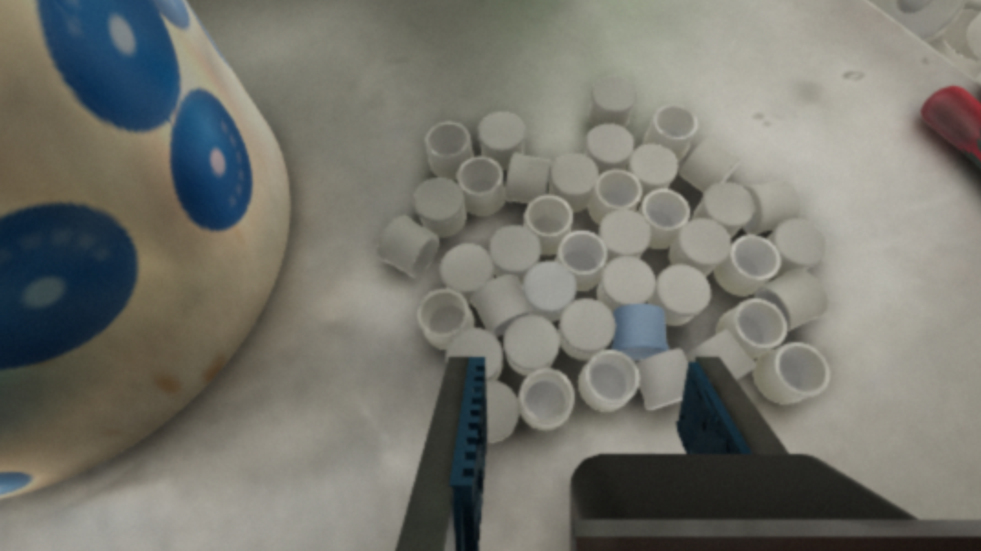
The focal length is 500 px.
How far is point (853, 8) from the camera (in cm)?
26.2
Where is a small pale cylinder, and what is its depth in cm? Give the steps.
Position in the image: (559, 290)
Opposite edges: (532, 310), (563, 266)
Span in the image = √((563 - 532)² + (310 - 266)²) = 54 px
Physical span ≈ 2.1 cm
Distance from the camera = focal length × physical span / span in the image = 500 × 2.1 / 54 = 19.4 cm
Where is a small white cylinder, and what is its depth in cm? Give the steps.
Position in the image: (625, 271)
Opposite edges: (596, 289), (653, 274)
Span in the image = √((653 - 596)² + (289 - 274)²) = 59 px
Physical span ≈ 2.2 cm
Distance from the camera = focal length × physical span / span in the image = 500 × 2.2 / 59 = 18.6 cm
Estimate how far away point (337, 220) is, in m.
0.218
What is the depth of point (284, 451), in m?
0.183
